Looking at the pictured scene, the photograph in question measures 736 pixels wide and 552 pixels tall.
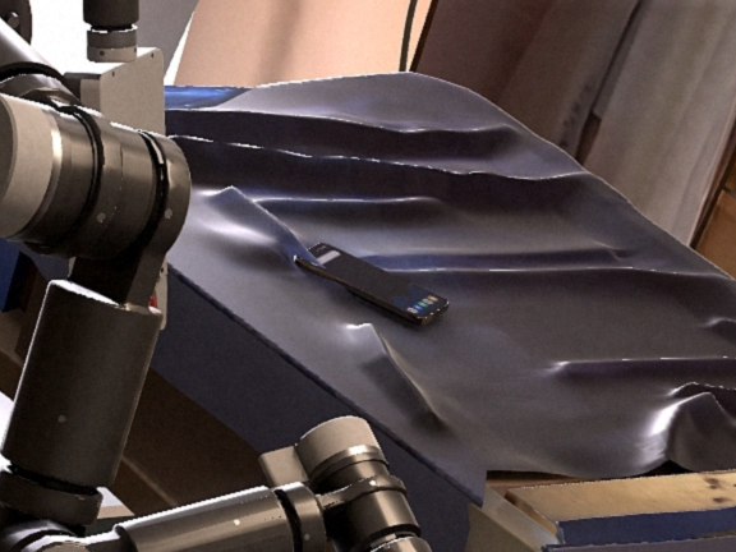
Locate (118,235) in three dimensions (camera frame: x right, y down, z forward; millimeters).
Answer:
(-167, -27, 2165)

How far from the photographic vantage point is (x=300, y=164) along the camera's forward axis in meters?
3.81

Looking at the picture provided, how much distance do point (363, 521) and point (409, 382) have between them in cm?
109.8

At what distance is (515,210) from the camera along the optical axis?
3.96 meters

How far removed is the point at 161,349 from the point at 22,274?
385mm

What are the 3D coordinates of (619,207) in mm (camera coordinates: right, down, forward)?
(313, -85, 4039)

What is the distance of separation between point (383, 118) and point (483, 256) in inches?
14.64

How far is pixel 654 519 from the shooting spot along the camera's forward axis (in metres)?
3.24

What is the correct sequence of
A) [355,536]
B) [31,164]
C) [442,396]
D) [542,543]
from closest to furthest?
[31,164], [355,536], [542,543], [442,396]

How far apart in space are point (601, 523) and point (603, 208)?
0.90m

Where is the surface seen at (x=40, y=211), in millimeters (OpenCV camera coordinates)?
(-214, -42, 2118)

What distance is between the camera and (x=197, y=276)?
347.2 cm

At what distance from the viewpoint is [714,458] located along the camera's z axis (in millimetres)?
3464

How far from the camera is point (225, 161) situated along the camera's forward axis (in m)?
3.76

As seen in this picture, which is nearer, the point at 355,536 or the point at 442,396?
the point at 355,536

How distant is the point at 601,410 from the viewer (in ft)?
11.44

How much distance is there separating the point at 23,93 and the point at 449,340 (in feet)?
4.61

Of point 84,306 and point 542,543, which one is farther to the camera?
point 542,543

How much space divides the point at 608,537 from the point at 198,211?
2.335 feet

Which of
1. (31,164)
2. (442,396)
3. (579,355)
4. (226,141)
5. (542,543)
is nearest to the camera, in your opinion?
(31,164)

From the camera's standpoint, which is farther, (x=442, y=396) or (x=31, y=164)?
(x=442, y=396)

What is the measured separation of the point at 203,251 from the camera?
3.54 m

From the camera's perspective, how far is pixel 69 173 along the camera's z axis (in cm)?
212.2
